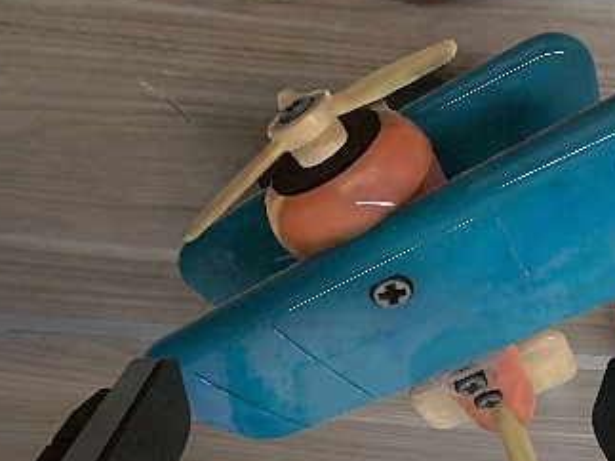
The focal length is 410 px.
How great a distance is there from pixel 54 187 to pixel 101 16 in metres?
0.131

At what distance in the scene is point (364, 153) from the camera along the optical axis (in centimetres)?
15.2

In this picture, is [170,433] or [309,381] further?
[309,381]

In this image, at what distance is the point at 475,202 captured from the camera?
0.132 m

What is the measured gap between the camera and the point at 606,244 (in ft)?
0.475

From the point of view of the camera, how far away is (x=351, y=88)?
0.151m

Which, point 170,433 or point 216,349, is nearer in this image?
point 170,433

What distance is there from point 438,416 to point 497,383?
0.084m

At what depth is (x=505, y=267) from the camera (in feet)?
0.496

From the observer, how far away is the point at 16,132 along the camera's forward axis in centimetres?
31.7

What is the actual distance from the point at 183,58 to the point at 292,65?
0.228 ft

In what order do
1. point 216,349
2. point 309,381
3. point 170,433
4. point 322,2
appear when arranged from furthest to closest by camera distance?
1. point 322,2
2. point 309,381
3. point 216,349
4. point 170,433

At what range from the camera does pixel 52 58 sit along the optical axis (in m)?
0.289

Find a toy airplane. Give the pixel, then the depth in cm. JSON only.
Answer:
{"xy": [391, 220], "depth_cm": 14.5}

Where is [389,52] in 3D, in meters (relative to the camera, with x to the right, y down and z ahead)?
(0.056, -0.115, 0.256)

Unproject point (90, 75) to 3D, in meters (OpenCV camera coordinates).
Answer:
(-0.136, -0.102, 0.291)

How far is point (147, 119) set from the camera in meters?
0.299

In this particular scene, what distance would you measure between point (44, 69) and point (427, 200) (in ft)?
0.905
